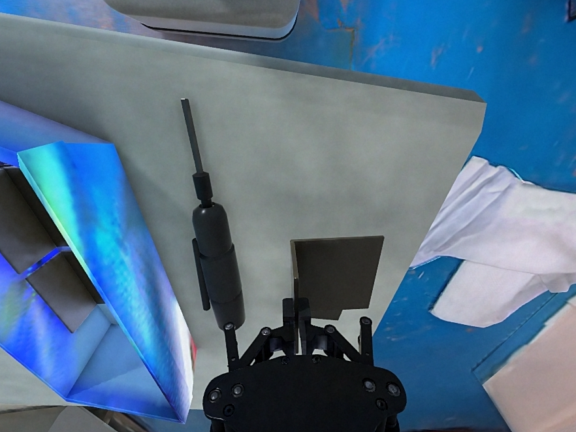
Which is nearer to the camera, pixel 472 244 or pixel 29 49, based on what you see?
pixel 29 49

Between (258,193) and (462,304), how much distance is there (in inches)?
70.30

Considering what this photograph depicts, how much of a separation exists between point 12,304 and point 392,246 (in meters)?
0.36

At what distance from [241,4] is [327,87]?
1.766ft

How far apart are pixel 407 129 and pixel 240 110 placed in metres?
0.14

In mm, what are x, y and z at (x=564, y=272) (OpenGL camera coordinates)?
(1436, -290, -1233)

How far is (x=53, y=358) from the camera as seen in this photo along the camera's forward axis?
22.3cm

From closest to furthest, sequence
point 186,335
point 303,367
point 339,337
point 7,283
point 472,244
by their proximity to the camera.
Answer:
point 303,367
point 339,337
point 7,283
point 186,335
point 472,244

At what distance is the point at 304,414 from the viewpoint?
9.6 cm

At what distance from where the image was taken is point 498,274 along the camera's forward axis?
1338 mm

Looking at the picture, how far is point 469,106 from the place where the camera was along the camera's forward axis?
19.1 cm

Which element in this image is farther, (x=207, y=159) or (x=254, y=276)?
(x=254, y=276)

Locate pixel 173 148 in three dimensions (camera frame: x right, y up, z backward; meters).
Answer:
(-0.097, 0.057, -0.189)

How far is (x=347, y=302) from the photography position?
0.673 feet

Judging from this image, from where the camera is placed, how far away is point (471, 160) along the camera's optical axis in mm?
1036

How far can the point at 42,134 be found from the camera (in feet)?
0.43

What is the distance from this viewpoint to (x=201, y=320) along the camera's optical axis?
0.985 ft
